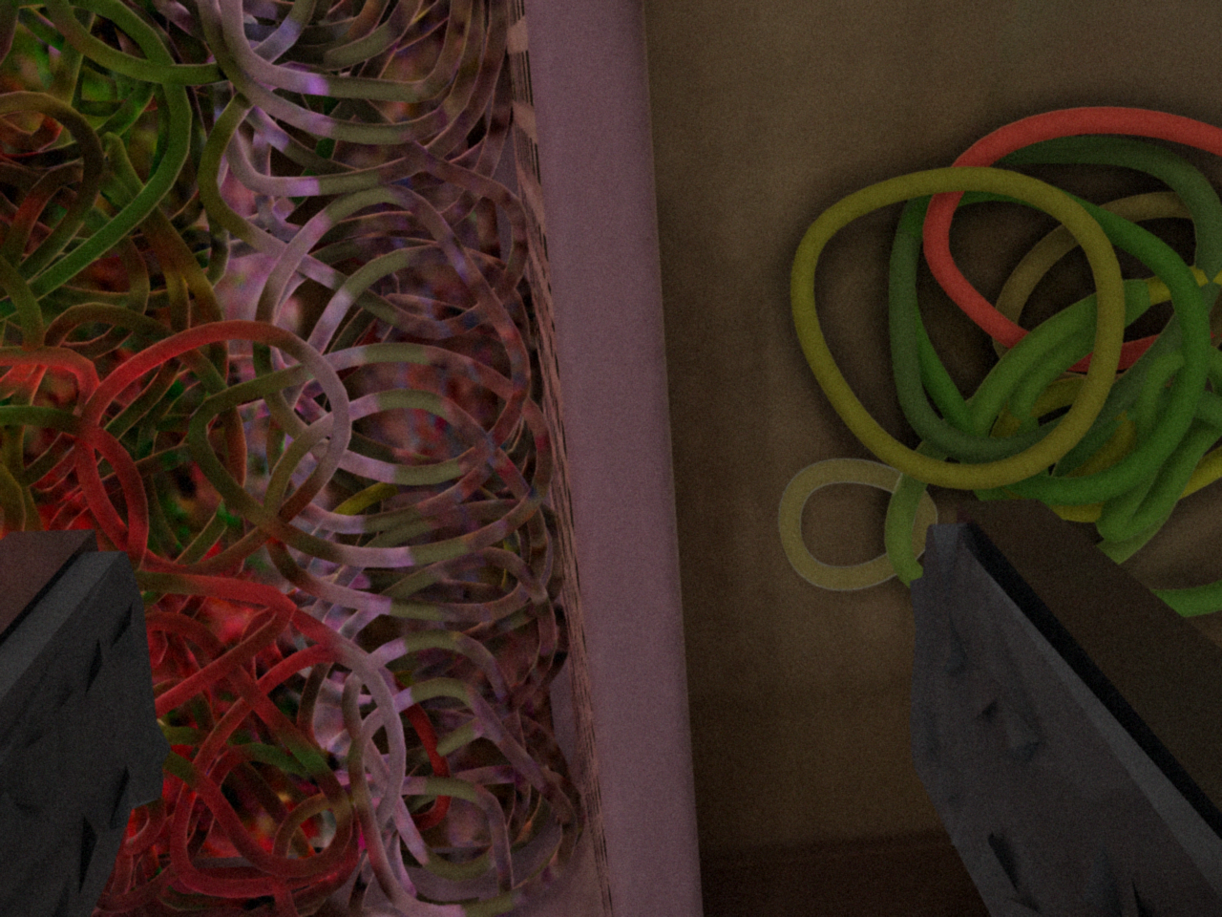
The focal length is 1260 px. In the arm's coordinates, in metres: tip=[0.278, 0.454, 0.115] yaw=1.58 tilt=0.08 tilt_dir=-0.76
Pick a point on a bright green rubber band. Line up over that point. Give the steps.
Bright green rubber band: at (1179, 421)
Where the gripper would land: (566, 428)
Gap right in the image: about 0.065 m
Gap up in the image: about -0.014 m
Image right, in the arm's axes = (cos(yaw), sin(yaw)) = (cos(1.58), sin(1.58)) = (-0.009, 1.000)
Image up, in the arm's axes = (-sin(yaw), cos(yaw)) = (-1.000, -0.009)
Move = gap right * image right + gap up * image up = 0.065 * (-0.009, 1.000) + (-0.014) * (-1.000, -0.009) = (0.013, 0.065) m
New position = tip + move = (0.278, 0.454) + (0.013, 0.065) = (0.291, 0.519) m
Length of the move = sqrt(0.013^2 + 0.065^2) = 0.066 m
Lined up before the move (within 0.02 m)? 0.066 >= 0.02, so no
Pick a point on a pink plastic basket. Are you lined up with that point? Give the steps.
Pink plastic basket: at (628, 671)
Where the gripper would land: (566, 428)
Gap right in the image: about 0.005 m
Gap up in the image: about -0.021 m
Image right, in the arm's axes = (cos(yaw), sin(yaw)) = (cos(1.58), sin(1.58)) = (-0.009, 1.000)
Image up, in the arm's axes = (-sin(yaw), cos(yaw)) = (-1.000, -0.009)
Move = gap right * image right + gap up * image up = 0.005 * (-0.009, 1.000) + (-0.021) * (-1.000, -0.009) = (0.021, 0.005) m
New position = tip + move = (0.278, 0.454) + (0.021, 0.005) = (0.299, 0.459) m
Length of the move = sqrt(0.021^2 + 0.005^2) = 0.022 m
Lined up (within 0.02 m)? 0.022 >= 0.02, so no
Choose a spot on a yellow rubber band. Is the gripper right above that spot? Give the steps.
Yellow rubber band: at (859, 205)
Where the gripper would land: (566, 428)
Gap right in the image: about 0.030 m
Gap up in the image: about 0.009 m
Image right, in the arm's axes = (cos(yaw), sin(yaw)) = (cos(1.58), sin(1.58)) = (-0.009, 1.000)
Image up, in the arm's axes = (-sin(yaw), cos(yaw)) = (-1.000, -0.009)
Move = gap right * image right + gap up * image up = 0.030 * (-0.009, 1.000) + 0.009 * (-1.000, -0.009) = (-0.009, 0.030) m
New position = tip + move = (0.278, 0.454) + (-0.009, 0.030) = (0.269, 0.484) m
Length of the move = sqrt((-0.009)^2 + 0.030^2) = 0.031 m
Lined up (within 0.02 m)? 0.031 >= 0.02, so no
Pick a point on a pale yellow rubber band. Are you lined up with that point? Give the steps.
Pale yellow rubber band: at (853, 470)
Where the gripper would land: (566, 428)
Gap right in the image: about 0.032 m
Gap up in the image: about -0.023 m
Image right, in the arm's axes = (cos(yaw), sin(yaw)) = (cos(1.58), sin(1.58)) = (-0.009, 1.000)
Image up, in the arm's axes = (-sin(yaw), cos(yaw)) = (-1.000, -0.009)
Move = gap right * image right + gap up * image up = 0.032 * (-0.009, 1.000) + (-0.023) * (-1.000, -0.009) = (0.023, 0.032) m
New position = tip + move = (0.278, 0.454) + (0.023, 0.032) = (0.301, 0.486) m
Length of the move = sqrt(0.023^2 + 0.032^2) = 0.039 m
Lined up (within 0.02 m)? 0.039 >= 0.02, so no
